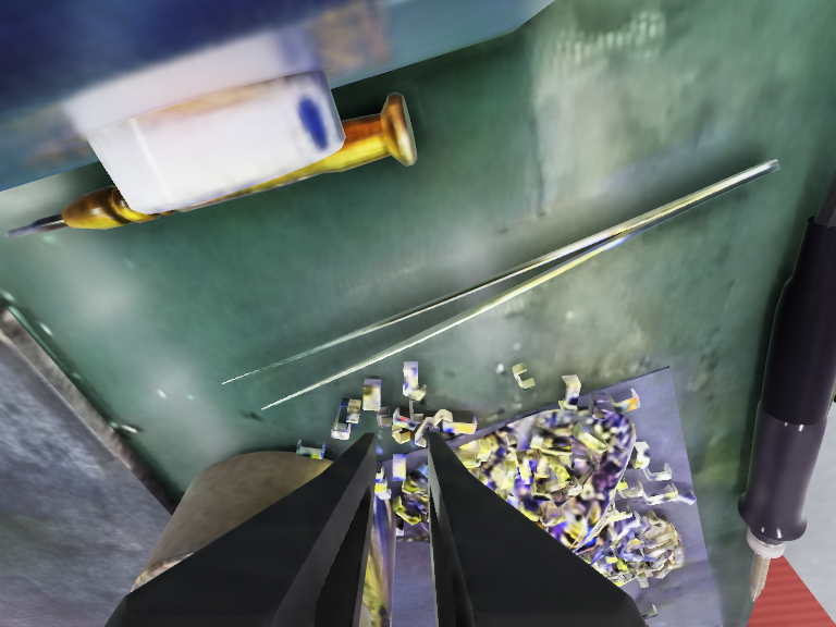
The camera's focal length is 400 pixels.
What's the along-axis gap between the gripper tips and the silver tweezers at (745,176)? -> 0.5 inches.
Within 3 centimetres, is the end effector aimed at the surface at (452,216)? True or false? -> False.
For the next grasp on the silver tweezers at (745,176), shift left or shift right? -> Right.
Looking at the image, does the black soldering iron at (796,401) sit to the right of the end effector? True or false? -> True.
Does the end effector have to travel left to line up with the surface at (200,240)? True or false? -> True.
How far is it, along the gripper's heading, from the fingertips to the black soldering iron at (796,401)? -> 0.8 inches.
